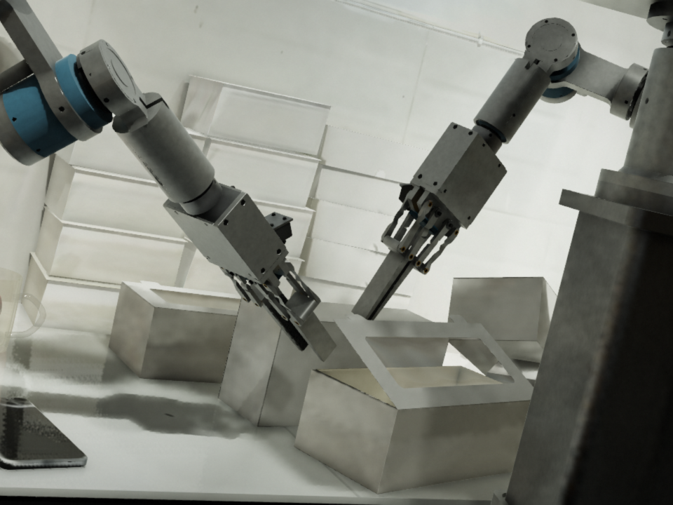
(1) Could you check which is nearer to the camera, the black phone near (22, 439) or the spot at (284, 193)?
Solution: the black phone near (22, 439)
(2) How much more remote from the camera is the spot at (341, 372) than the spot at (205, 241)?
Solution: roughly 157 millimeters
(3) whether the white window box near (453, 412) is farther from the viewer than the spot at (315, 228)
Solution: no
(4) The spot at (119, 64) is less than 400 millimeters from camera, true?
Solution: no
